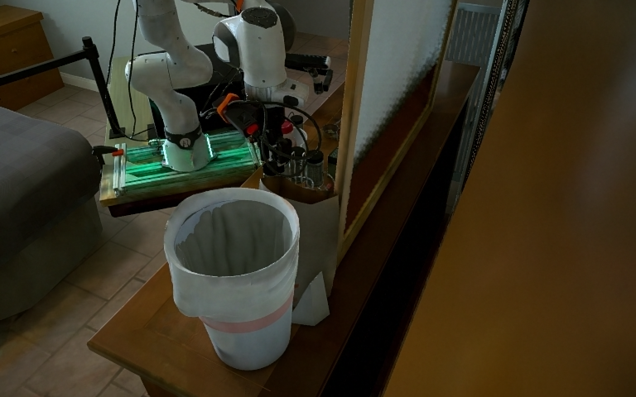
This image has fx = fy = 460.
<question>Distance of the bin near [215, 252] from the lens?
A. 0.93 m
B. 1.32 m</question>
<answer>A. 0.93 m</answer>
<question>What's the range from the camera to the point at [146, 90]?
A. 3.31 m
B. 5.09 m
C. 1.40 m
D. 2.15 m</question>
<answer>C. 1.40 m</answer>
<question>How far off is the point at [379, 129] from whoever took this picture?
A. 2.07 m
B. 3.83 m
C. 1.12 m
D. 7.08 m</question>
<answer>C. 1.12 m</answer>
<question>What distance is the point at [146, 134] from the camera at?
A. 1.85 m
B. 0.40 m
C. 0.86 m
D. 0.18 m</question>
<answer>A. 1.85 m</answer>
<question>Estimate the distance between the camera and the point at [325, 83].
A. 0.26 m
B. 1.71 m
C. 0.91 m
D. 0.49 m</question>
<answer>B. 1.71 m</answer>
